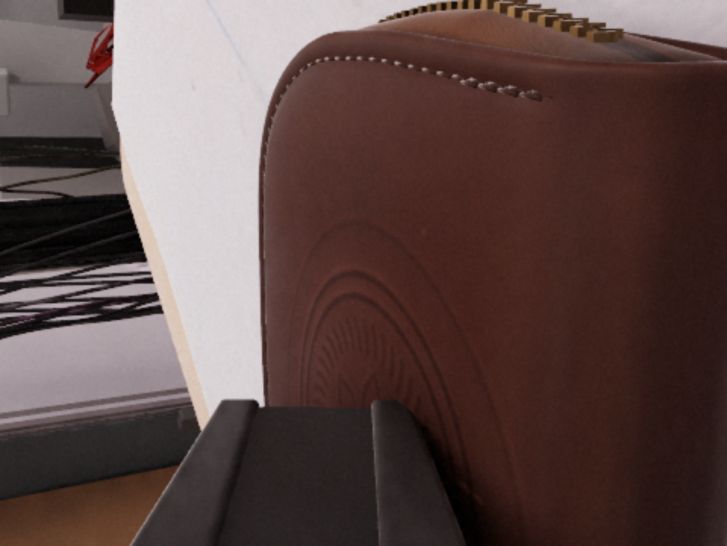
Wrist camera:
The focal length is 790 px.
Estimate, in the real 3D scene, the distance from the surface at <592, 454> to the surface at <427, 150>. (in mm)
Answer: 35
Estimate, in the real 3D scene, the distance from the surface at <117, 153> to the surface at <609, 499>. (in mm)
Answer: 1250
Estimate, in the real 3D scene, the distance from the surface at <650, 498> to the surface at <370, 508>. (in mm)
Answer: 26
